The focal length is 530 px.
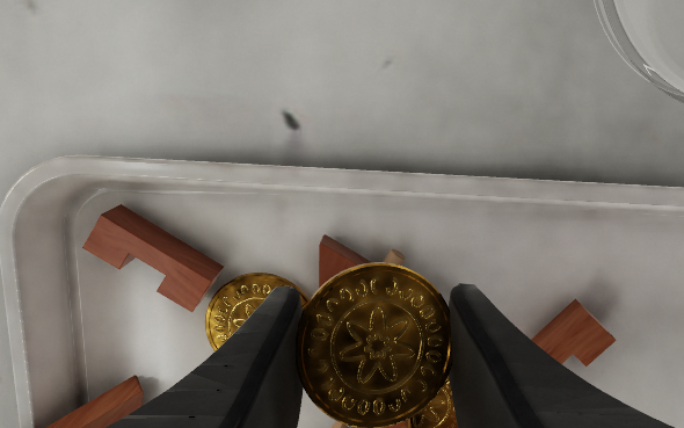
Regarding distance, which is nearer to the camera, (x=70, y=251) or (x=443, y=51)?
(x=443, y=51)

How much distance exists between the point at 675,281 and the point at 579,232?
3.5 centimetres

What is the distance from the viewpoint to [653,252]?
155 mm

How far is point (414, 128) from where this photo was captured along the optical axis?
0.155 metres

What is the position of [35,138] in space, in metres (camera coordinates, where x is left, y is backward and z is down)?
(0.091, -0.166, -0.023)

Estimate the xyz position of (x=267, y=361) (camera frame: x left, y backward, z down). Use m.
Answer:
(0.012, -0.090, 0.024)

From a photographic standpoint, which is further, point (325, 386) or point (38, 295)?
point (38, 295)

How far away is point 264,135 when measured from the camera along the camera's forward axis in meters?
0.159

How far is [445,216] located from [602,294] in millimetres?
55

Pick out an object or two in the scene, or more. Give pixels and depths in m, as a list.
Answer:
- notched wooden stick (583, 332): 0.151 m

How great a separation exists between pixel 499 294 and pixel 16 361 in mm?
145

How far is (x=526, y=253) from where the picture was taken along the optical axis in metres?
0.158

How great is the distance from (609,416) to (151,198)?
137mm

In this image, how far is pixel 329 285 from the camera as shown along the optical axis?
0.363 feet

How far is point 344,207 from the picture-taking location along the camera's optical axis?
16.0 centimetres

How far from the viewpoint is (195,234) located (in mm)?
166

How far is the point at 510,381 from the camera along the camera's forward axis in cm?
7.9

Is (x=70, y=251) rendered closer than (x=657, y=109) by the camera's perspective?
No
